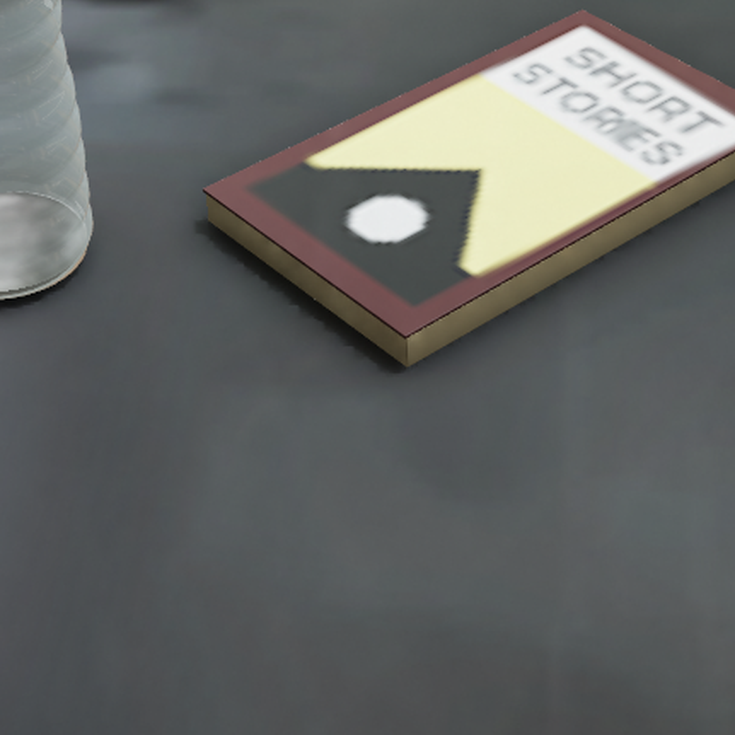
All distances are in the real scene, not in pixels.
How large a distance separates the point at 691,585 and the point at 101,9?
0.385 m

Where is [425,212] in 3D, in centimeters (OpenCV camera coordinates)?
(1.9, -5.2, 95.7)

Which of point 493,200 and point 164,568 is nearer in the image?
point 164,568

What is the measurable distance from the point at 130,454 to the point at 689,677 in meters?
0.195

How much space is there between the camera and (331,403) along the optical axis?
35.52 inches

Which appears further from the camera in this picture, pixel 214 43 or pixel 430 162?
pixel 214 43

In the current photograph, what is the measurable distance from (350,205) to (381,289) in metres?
0.048

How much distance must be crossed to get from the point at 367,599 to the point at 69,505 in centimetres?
10.2

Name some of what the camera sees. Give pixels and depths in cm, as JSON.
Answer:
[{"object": "book", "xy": [543, 113], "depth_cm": 100.1}]

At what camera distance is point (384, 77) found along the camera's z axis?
1.049m

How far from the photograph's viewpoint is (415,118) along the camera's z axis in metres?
1.002

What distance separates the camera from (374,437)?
888 millimetres

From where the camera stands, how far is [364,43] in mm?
1068

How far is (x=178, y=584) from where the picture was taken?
0.839 metres

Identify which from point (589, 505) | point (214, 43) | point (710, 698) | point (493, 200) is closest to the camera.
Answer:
point (710, 698)

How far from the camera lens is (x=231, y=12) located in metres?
1.088

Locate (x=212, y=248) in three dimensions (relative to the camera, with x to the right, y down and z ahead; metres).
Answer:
(-0.053, -0.041, 0.970)

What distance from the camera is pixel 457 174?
974mm
